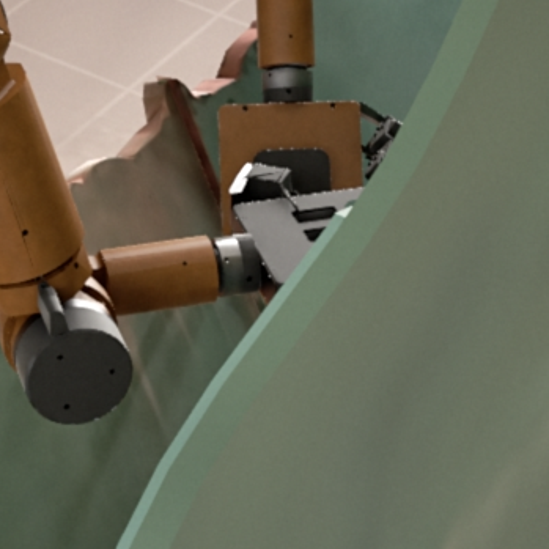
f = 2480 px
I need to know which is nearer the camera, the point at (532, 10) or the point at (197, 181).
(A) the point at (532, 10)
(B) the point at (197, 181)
A
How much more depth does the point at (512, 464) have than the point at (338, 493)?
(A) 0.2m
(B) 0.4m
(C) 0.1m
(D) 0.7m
B
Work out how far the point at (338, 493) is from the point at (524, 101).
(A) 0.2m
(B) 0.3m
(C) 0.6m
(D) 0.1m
B
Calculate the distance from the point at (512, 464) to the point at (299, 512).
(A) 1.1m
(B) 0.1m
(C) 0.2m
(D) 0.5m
D
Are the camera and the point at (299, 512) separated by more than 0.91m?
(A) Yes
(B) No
A
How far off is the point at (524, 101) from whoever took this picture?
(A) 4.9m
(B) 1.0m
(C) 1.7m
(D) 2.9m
C
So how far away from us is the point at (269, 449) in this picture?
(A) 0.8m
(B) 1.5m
B
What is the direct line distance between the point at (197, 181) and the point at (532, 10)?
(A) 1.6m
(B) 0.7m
B
